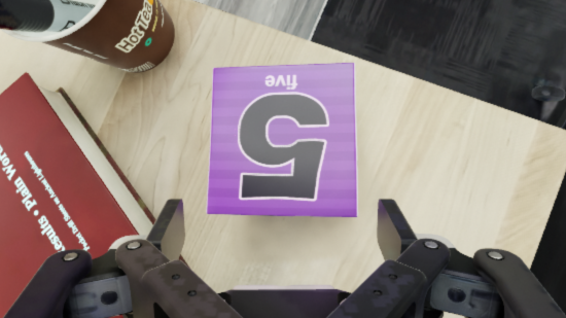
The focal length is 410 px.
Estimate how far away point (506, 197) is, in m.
0.273
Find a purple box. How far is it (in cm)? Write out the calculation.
Pixel: (284, 137)
Opposite edges: (281, 65), (281, 215)
Apparent span = 215 − 65 = 150 px
Physical span ≈ 8.2 cm
Depth = focal length × physical span / apparent span = 410 × 8.2 / 150 = 22.4 cm
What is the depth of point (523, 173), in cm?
27.3
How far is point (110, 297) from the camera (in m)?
0.134
